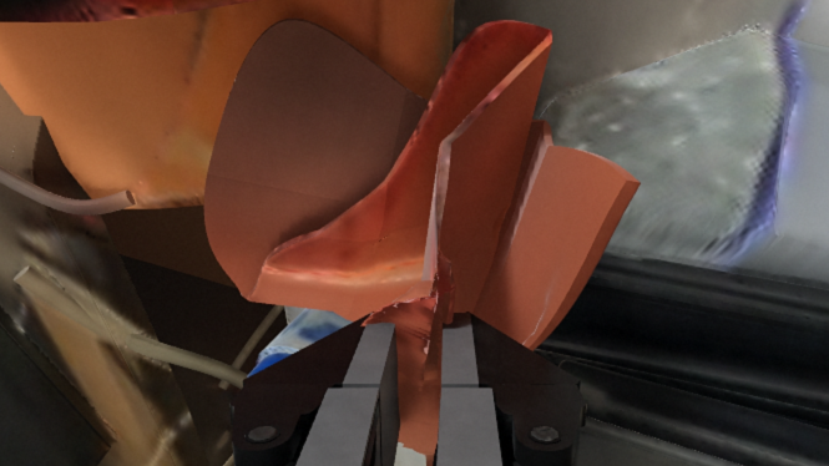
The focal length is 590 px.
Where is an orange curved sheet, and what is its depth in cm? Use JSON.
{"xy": [453, 196], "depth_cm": 15.7}
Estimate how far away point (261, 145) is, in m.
0.168
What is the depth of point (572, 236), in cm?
10.8
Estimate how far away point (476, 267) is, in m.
0.196
